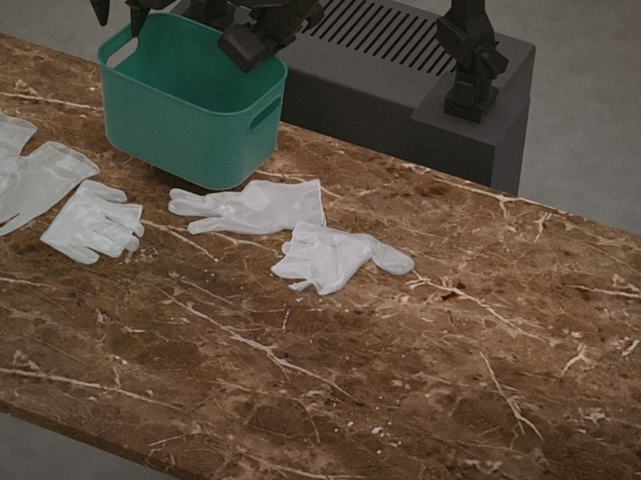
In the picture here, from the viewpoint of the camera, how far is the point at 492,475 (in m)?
2.784

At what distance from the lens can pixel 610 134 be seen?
15.079ft

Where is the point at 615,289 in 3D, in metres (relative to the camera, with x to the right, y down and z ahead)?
(0.401, 0.068, 3.070)

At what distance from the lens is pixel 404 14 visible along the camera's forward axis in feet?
12.239

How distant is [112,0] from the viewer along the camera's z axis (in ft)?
16.034

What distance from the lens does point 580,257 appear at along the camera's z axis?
10.235 ft

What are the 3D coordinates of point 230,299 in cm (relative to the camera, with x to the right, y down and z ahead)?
(-12.1, 7.9, 301.7)

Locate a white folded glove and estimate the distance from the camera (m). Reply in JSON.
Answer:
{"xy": [313, 245], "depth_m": 3.094}

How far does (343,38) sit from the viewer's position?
3.666 metres

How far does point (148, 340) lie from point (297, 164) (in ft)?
1.427

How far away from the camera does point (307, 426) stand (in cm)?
283.5

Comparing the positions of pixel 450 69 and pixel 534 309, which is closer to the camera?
pixel 534 309

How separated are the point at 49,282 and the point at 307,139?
486 mm

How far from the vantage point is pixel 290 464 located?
9.127 feet

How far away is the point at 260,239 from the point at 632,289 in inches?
20.26

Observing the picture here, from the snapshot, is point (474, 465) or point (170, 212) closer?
point (474, 465)

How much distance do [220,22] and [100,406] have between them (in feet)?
2.786

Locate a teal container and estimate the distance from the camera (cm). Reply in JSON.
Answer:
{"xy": [177, 94], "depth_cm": 326.7}

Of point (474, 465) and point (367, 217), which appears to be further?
point (367, 217)
